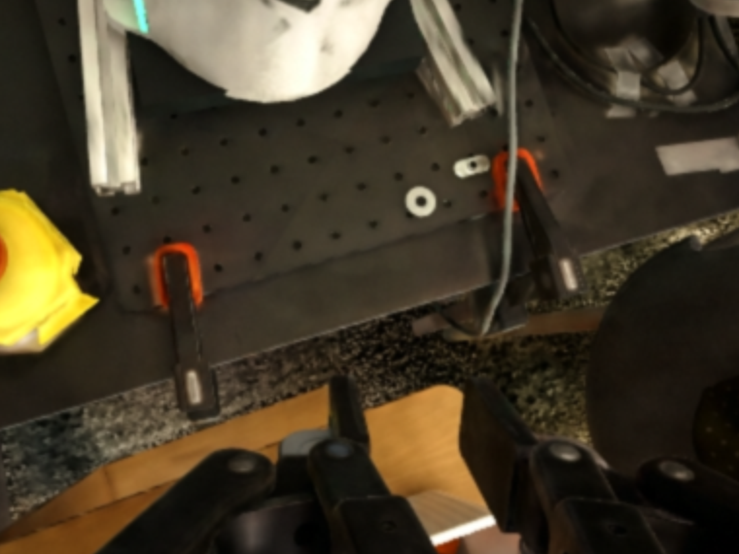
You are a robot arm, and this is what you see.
distance from camera to the clamp at x=189, y=352 (m) = 0.347
measured depth of the yellow emergency stop button at x=8, y=271 (m) = 0.309
farther from camera (pixel x=236, y=133 vs pixel x=524, y=459) = pixel x=236, y=133
closer: pixel x=720, y=280 or pixel x=450, y=158 = pixel x=450, y=158
